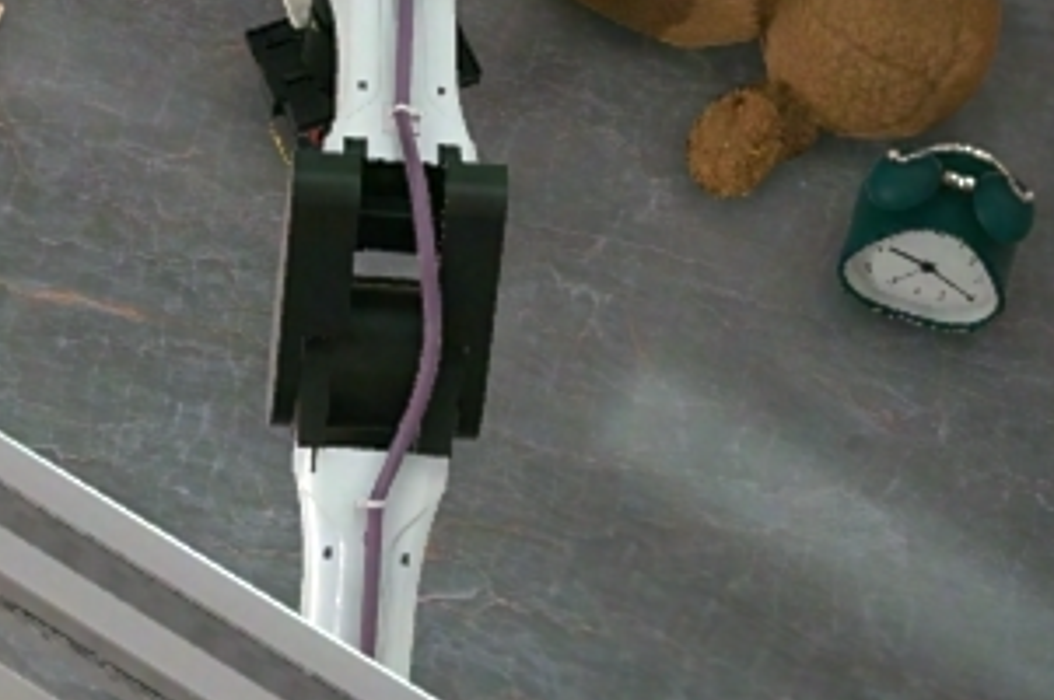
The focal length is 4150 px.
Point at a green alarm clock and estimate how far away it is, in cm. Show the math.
Position in the image: (929, 271)
Edge pixels: (908, 321), (966, 147)
Span in pixels = √((966 - 908)² + (321 - 147)²) = 183 px
Real span ≈ 9.4 cm
Depth = focal length · real span / span in pixels = 4150 · 9.4 / 183 = 213.2 cm
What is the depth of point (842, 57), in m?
2.051
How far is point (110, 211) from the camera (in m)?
2.088
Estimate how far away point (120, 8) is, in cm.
213.5
